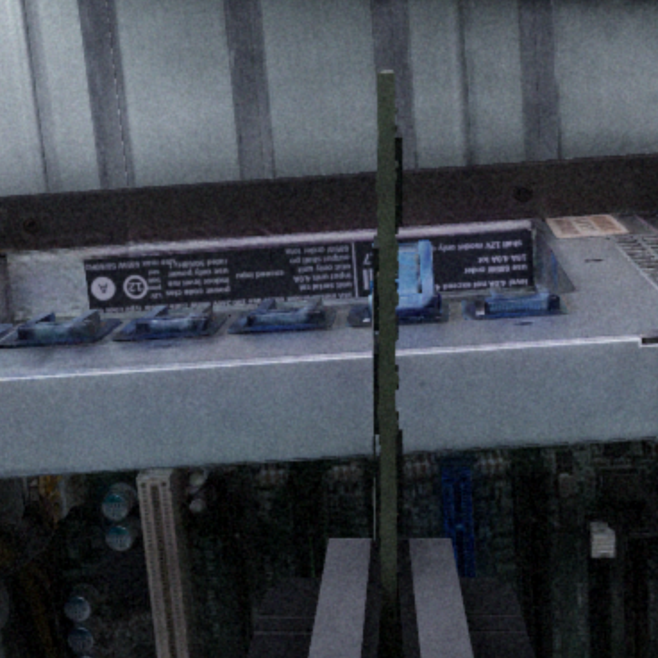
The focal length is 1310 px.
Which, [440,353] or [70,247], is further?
[70,247]

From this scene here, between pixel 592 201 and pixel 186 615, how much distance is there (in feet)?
0.521

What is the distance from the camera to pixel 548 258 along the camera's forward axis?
1.021 ft

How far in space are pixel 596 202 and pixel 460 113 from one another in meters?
0.047

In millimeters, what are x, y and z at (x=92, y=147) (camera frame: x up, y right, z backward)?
(51, -66, -374)

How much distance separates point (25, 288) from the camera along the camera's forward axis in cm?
36.4

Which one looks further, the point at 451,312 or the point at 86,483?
the point at 86,483

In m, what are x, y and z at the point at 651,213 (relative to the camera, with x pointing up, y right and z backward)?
(0.030, 0.084, -0.339)

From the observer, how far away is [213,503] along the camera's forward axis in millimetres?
367

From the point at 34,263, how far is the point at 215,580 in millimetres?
101

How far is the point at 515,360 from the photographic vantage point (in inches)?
7.83

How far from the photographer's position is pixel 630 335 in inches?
7.82

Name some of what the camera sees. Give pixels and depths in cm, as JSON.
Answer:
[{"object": "ram stick", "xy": [385, 489], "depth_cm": 13.9}]

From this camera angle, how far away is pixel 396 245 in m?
0.134

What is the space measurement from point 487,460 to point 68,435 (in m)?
0.174

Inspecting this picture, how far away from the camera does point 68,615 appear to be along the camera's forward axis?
1.212ft

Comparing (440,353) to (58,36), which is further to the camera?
(58,36)

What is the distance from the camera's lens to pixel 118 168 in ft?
1.269
